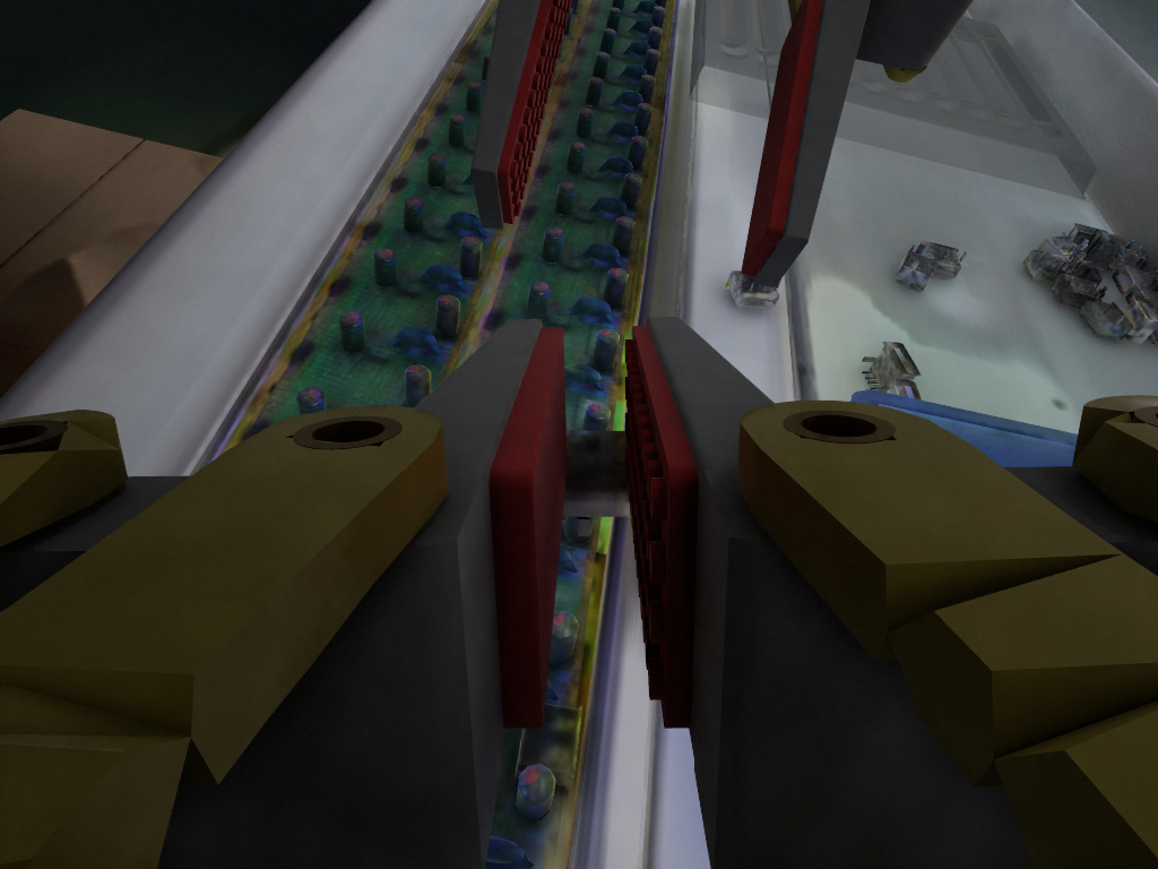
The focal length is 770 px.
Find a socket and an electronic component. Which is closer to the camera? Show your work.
Socket: pixel (898, 363), depth ≈ 22.7 cm
Electronic component: pixel (1109, 325), depth ≈ 27.0 cm
Depths: 22.7 < 27.0
Answer: socket
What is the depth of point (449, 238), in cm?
25.5
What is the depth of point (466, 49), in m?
0.359
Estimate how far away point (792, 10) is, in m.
0.183
